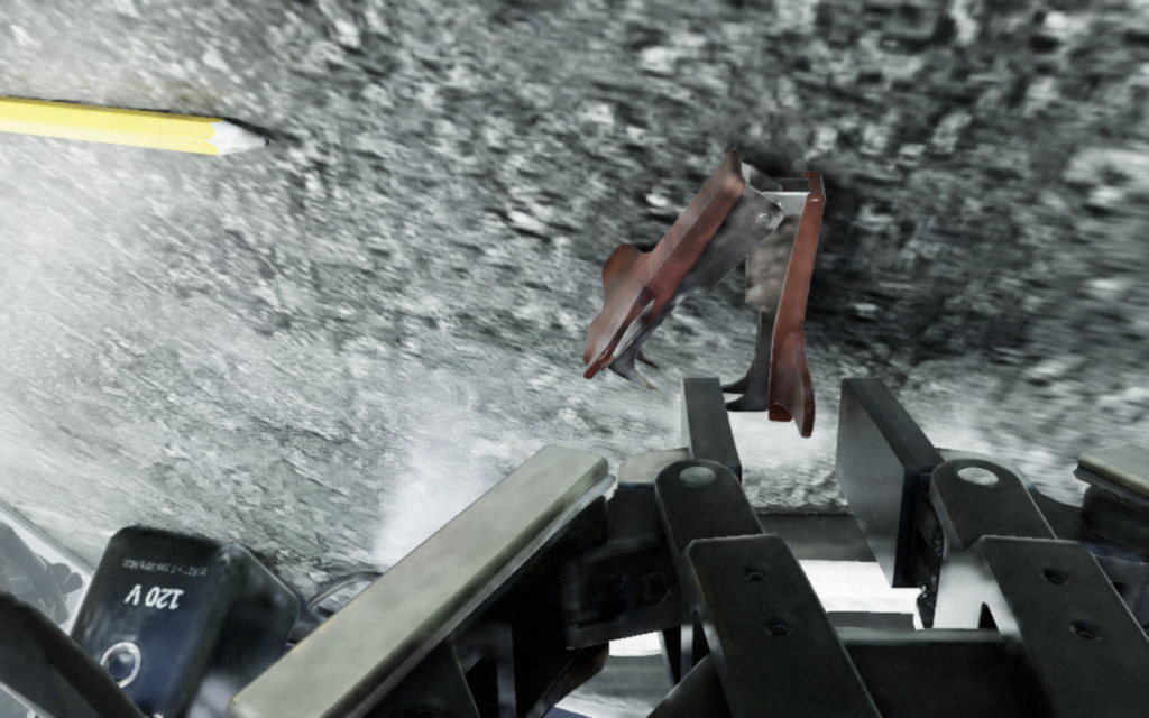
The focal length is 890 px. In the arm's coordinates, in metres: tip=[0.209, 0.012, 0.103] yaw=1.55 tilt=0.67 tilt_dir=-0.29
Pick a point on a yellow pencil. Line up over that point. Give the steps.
Yellow pencil: pixel (195, 138)
Where the gripper would land: (783, 371)
Gap right in the picture ≈ -0.126 m
Gap up in the picture ≈ 0.025 m
Picture right, in the arm's axes = (cos(yaw), sin(yaw)) = (cos(1.55), sin(1.55)) = (0.021, 1.000)
Picture up, in the arm's axes = (-sin(yaw), cos(yaw)) = (-1.000, 0.021)
Move = gap right × picture right + gap up × picture up = -0.126 × (0.021, 1.000) + 0.025 × (-1.000, 0.021) = (-0.028, -0.125) m
Goal = tip + move = (0.209, 0.012) + (-0.028, -0.125) = (0.181, -0.113) m
Distance to move = √((-0.028)² + (-0.125)²) = 0.128 m
Lined up before moving (within 0.02 m)? 0.128 ≥ 0.02, so no
